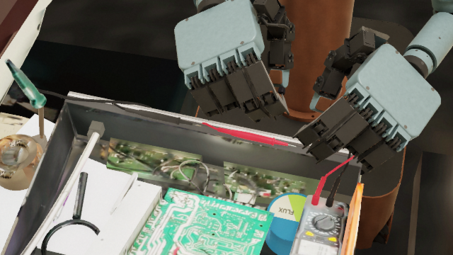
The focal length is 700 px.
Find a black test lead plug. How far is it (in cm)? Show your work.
Position in the image: (330, 196)
Opposite edges: (328, 206), (337, 177)
Apparent size = sqrt((337 - 328)^2 + (206 - 177)^2) = 30 px
Actual size ≈ 4.3 cm
Distance from the camera = focal length * actual size / apparent size = 700 * 4.3 / 30 = 100.3 cm
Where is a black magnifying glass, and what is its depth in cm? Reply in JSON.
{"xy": [76, 218], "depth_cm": 103.1}
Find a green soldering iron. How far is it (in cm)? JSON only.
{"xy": [25, 84], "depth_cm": 99.2}
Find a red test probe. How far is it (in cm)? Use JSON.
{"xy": [246, 137], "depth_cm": 103.2}
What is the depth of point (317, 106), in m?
0.94
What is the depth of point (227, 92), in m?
0.87
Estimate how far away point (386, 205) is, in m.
1.48
